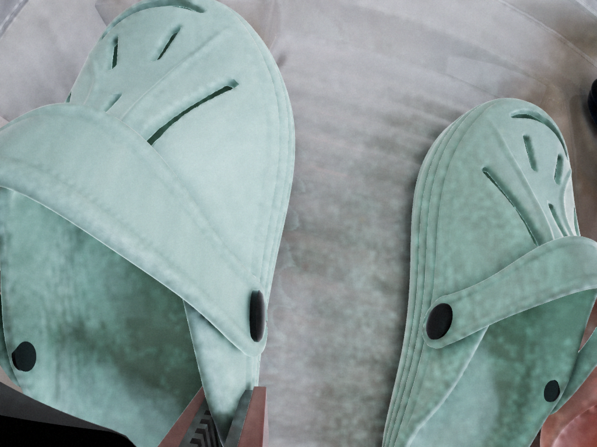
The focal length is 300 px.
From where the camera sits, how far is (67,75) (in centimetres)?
21.2

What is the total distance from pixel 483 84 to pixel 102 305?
280 millimetres

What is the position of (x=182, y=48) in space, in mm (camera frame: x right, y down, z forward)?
(-42, -63, 90)

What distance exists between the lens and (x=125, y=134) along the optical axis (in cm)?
4.3

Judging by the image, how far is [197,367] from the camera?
0.313 feet

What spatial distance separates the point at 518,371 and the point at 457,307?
0.08 meters

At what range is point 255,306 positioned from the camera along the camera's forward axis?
7.2 centimetres

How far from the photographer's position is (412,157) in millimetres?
173

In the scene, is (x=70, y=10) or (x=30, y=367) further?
(x=70, y=10)

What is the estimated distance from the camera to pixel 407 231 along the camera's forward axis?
0.16 meters

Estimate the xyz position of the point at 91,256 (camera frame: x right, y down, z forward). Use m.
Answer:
(-0.086, 0.014, 0.103)

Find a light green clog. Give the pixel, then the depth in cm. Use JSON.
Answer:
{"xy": [461, 387], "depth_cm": 12.4}

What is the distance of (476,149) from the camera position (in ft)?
0.42

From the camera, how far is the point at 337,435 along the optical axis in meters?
0.13

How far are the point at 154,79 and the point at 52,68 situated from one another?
24.4 centimetres

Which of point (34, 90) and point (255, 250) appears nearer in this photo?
point (255, 250)

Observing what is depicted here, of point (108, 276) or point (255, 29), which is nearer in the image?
point (108, 276)

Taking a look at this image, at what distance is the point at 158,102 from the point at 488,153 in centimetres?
14.2
